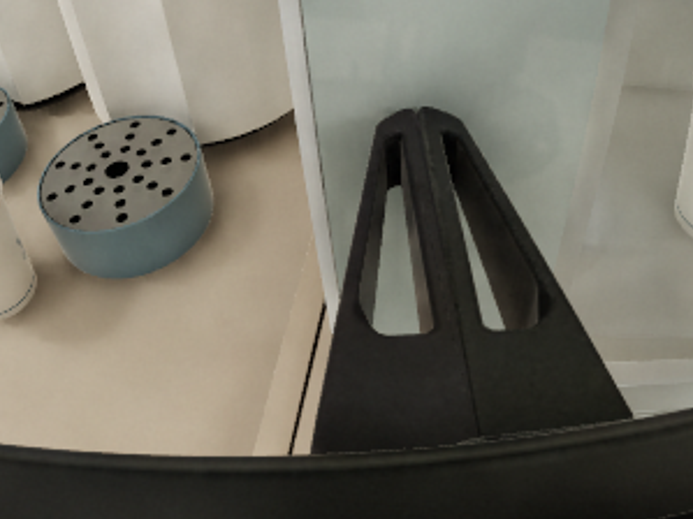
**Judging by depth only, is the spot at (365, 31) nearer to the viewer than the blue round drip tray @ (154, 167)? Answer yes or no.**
Yes.

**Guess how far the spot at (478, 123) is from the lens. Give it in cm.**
Roughly 11.8 centimeters from the viewpoint.

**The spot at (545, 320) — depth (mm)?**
I'd say 73 millimeters.

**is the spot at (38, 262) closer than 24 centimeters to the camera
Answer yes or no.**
No.

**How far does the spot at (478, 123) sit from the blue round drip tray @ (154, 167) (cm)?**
Close to 32.2 centimeters.

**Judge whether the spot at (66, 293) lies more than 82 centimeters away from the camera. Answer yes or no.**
No.

